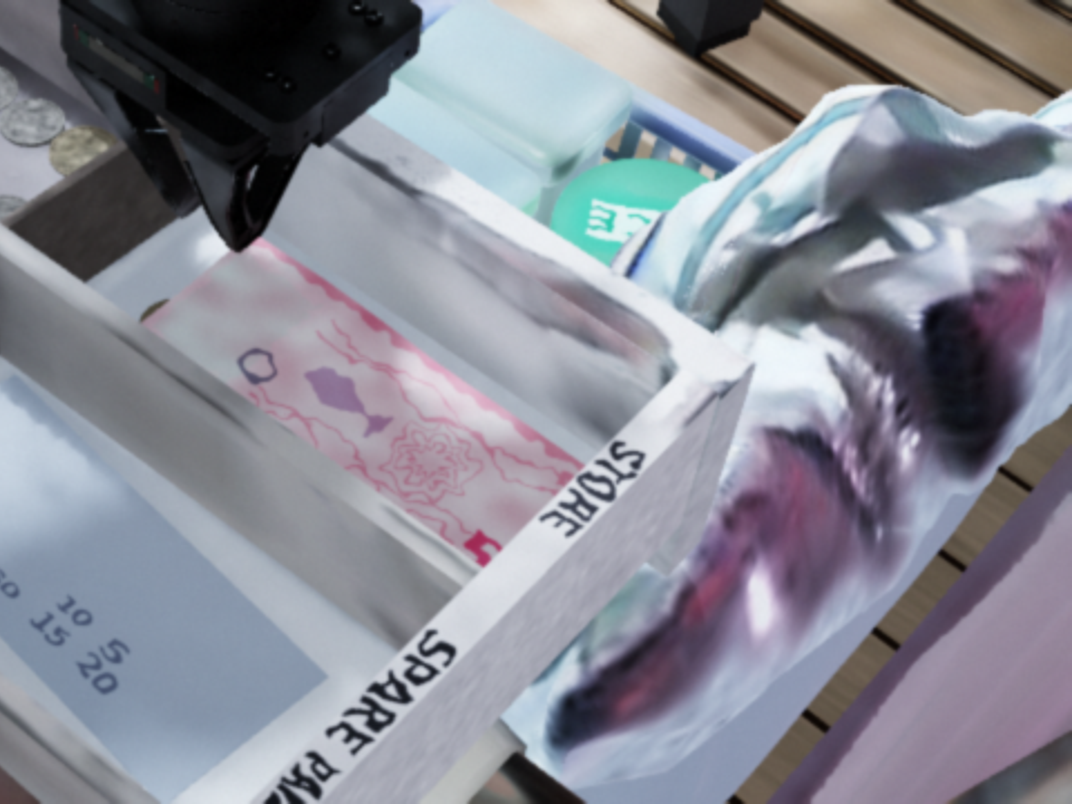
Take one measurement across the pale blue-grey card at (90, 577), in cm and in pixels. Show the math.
Physical size ≈ 6.4 cm
Endpoints: (13, 651), (158, 513)
Apparent size = √((158 - 13)² + (651 - 513)²) = 200 px
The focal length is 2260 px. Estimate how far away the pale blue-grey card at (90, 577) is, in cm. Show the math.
Distance from the camera = focal length × physical size / apparent size = 2260 × 6.4 / 200 = 72.3 cm
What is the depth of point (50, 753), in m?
0.59
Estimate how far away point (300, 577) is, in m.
0.69
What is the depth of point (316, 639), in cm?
67.5
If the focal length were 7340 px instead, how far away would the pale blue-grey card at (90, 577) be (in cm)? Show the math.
Distance from the camera = focal length × physical size / apparent size = 7340 × 6.4 / 200 = 234.9 cm
